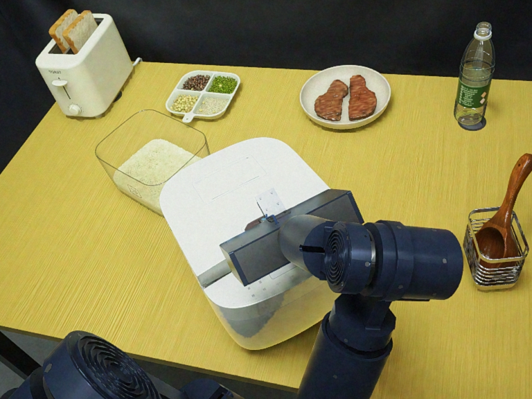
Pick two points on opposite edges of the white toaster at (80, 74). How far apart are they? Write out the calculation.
Actual size ≈ 22.5 cm
Edges: (50, 92), (125, 48)
Size in the image = √((125 − 50)² + (92 − 48)²) = 87 px
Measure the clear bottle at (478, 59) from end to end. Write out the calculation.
Actual size ≈ 22.2 cm
Edges: (465, 124), (486, 22)
Size in the image = √((486 − 465)² + (124 − 22)²) = 104 px
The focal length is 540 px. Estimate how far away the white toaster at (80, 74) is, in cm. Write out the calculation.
Distance = focal length × actual size / size in the image = 540 × 22.5 / 87 = 139.7 cm
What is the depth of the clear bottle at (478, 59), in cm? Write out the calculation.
Distance = focal length × actual size / size in the image = 540 × 22.2 / 104 = 115.3 cm
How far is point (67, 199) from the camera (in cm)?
119.4
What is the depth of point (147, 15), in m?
1.481
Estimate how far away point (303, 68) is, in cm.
152.7
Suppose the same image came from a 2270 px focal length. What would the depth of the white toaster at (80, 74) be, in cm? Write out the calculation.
Distance = focal length × actual size / size in the image = 2270 × 22.5 / 87 = 587.1 cm
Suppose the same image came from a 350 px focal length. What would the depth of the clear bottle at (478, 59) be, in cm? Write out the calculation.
Distance = focal length × actual size / size in the image = 350 × 22.2 / 104 = 74.7 cm
